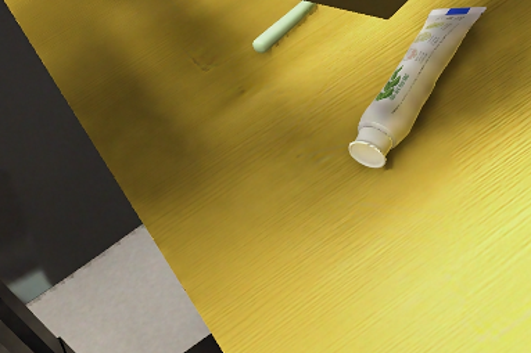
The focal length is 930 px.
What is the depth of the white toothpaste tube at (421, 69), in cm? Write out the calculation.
Physical size ≈ 3.1 cm
Opposite edges: (403, 57), (436, 79)
Size in pixels = √((436 − 403)² + (79 − 57)²) = 40 px
Distance = focal length × physical size ÷ size in pixels = 930 × 3.1 ÷ 40 = 72.1 cm
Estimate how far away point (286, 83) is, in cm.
80.2
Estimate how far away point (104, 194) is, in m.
1.848
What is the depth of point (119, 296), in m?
1.800
